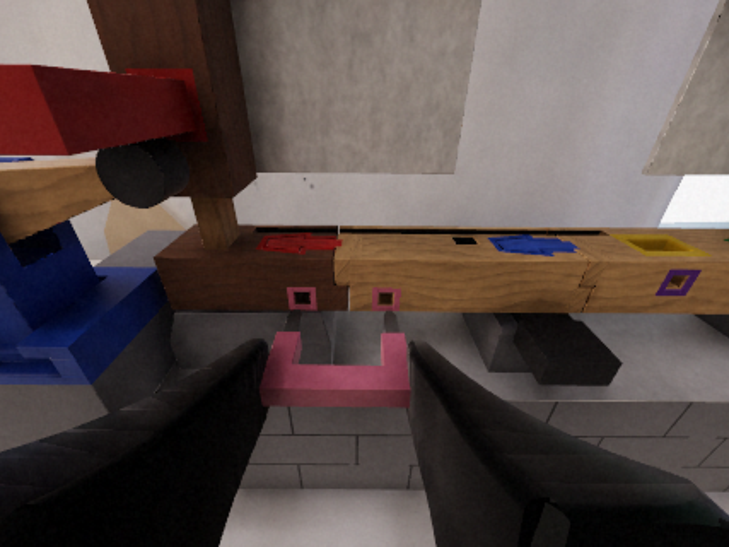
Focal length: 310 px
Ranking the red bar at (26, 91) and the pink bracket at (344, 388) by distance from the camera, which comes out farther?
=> The pink bracket.
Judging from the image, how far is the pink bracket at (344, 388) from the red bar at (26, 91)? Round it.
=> 9 centimetres.
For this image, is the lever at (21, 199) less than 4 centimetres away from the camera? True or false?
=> False.
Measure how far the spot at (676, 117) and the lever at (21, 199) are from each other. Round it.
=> 24 centimetres.
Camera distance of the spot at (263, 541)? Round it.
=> 15 centimetres.
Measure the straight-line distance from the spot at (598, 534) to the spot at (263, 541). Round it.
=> 18 centimetres.
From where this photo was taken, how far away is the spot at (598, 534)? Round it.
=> 3 centimetres.
